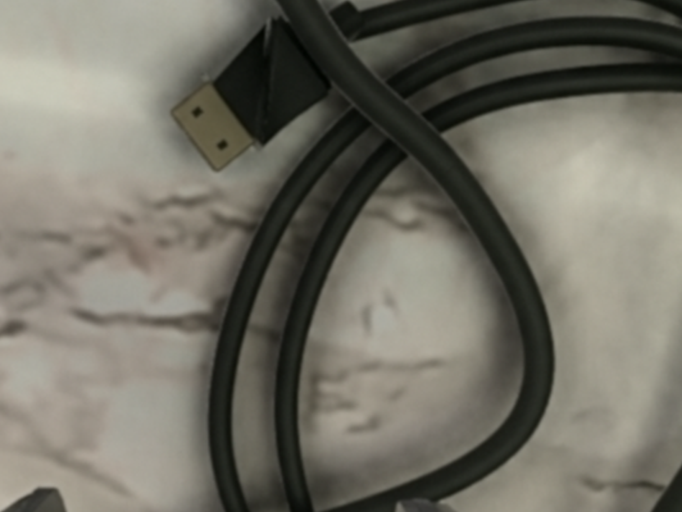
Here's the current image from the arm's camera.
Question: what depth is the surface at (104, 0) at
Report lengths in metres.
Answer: Around 0.198 metres

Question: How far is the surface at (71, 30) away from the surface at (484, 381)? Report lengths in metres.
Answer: Around 0.106 metres

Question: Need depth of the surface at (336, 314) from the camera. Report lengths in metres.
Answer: Around 0.207 metres

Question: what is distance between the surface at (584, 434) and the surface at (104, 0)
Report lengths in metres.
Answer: Around 0.128 metres

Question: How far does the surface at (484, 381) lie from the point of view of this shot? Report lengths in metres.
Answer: Around 0.210 metres

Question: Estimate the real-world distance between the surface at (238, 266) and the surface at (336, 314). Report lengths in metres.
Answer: Around 0.022 metres

